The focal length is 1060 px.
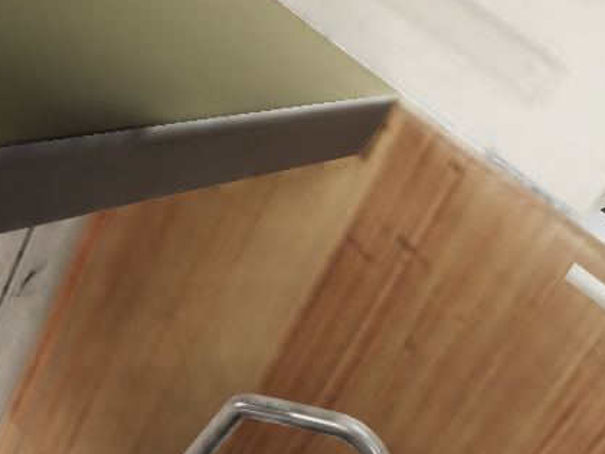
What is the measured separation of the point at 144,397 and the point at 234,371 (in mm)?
24

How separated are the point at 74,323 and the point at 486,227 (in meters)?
0.10

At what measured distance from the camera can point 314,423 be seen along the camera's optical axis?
129 mm

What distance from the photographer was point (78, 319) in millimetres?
223

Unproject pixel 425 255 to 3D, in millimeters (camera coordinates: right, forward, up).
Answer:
(21, 176, -5)

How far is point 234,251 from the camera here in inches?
7.80

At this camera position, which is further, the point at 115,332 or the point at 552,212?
the point at 115,332

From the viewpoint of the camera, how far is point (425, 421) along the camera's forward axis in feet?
0.60

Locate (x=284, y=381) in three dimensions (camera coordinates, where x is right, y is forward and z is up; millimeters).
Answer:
(-3, 197, -29)

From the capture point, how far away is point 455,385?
0.18 meters

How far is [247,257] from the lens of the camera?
7.75 inches

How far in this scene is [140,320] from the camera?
0.701ft

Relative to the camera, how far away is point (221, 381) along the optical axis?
0.20m

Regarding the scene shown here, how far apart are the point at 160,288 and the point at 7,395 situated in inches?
2.07

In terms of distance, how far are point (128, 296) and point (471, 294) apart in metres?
0.07

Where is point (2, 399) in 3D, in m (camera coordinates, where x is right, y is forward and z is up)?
(-0.065, 0.240, -0.038)

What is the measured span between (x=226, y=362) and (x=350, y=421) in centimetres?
7.9

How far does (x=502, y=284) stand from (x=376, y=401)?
0.110 ft

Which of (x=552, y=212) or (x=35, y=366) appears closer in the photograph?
(x=552, y=212)

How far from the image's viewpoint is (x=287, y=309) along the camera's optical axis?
0.19 metres
